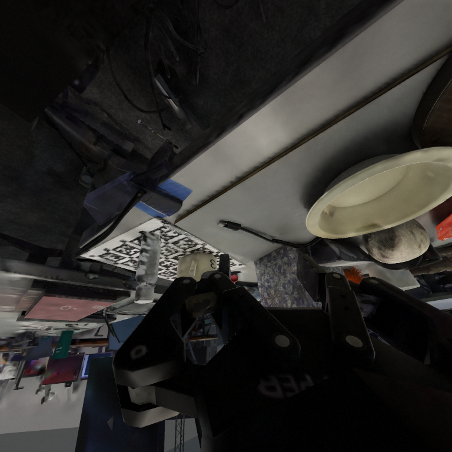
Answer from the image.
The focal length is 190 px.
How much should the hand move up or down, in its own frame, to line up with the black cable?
0.2 inches up
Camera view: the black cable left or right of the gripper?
left
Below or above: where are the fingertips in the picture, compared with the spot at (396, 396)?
above
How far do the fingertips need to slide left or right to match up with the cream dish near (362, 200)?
6.4 inches right
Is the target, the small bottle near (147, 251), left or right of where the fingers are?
left
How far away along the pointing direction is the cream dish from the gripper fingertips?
4.5 inches
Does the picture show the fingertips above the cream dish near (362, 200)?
no
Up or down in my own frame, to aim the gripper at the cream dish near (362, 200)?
up
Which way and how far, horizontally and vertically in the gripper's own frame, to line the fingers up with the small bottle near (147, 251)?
5.9 inches left; 1.5 inches down
